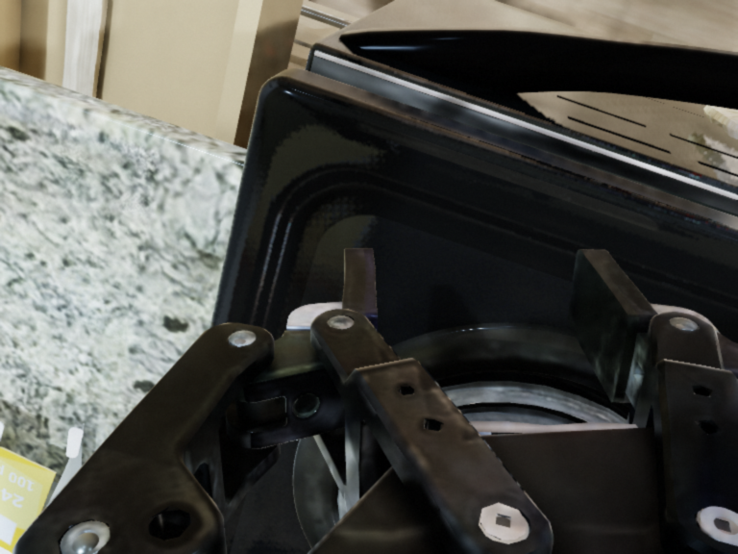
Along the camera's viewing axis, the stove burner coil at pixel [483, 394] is 25.0 centimeters out.
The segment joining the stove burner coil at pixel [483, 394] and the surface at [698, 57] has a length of 16.3 centimeters.
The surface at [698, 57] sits 26.5 centimeters from the camera.
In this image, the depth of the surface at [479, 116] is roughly 25.1 centimeters.
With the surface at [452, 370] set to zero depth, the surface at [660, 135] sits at 4.8 centimeters.
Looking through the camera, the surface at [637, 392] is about 13.3 centimeters away.
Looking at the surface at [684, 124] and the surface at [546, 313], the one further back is the surface at [684, 124].
